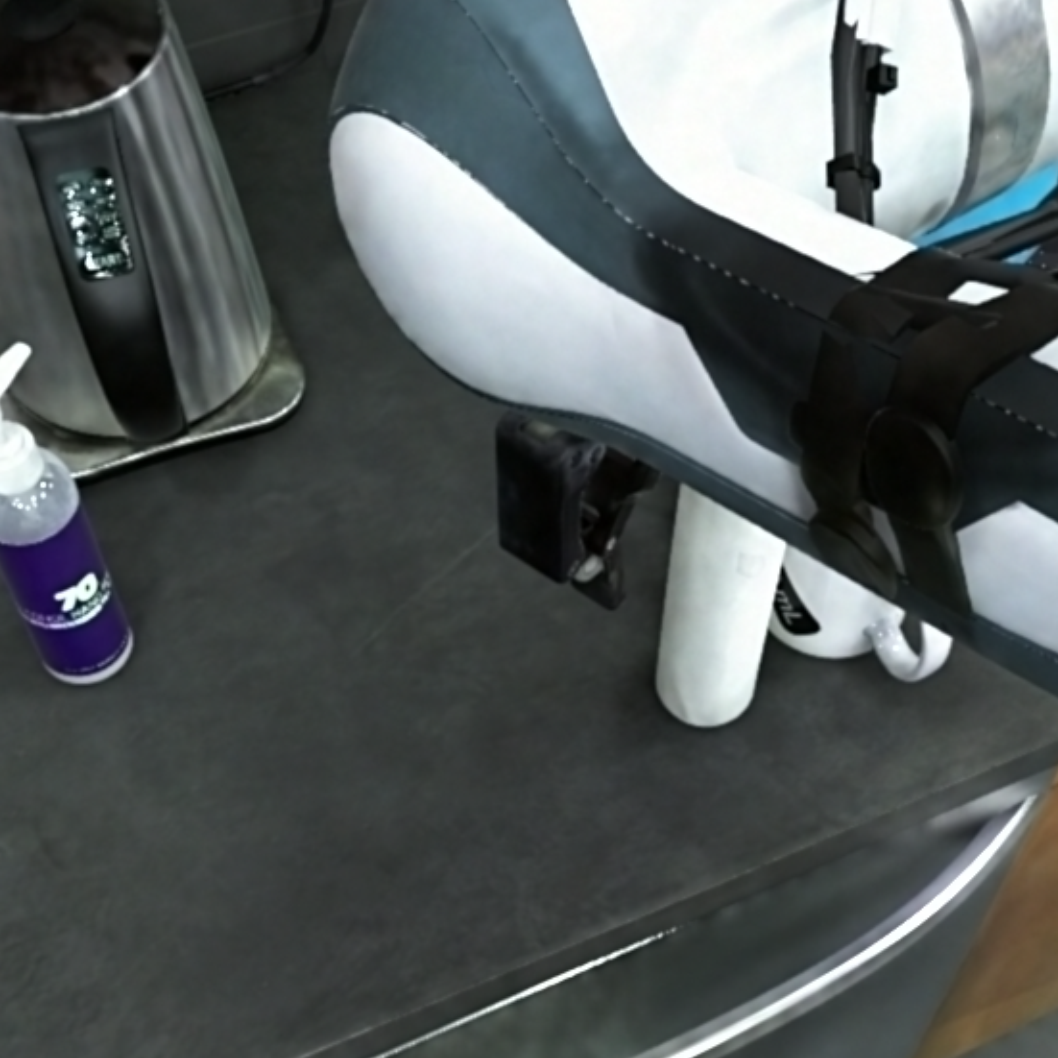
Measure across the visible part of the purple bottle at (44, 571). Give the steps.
Actual size ≈ 4.6 cm
Edges: (7, 586), (99, 551)
Size in the image = √((99 - 7)² + (586 - 551)²) = 98 px
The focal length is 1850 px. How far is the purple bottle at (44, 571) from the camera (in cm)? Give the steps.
Distance = focal length × actual size / size in the image = 1850 × 4.6 / 98 = 86.8 cm
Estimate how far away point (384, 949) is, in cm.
89.7
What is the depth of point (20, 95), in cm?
84.1
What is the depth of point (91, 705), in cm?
95.5
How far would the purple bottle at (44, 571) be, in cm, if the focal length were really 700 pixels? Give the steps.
Distance = focal length × actual size / size in the image = 700 × 4.6 / 98 = 32.9 cm
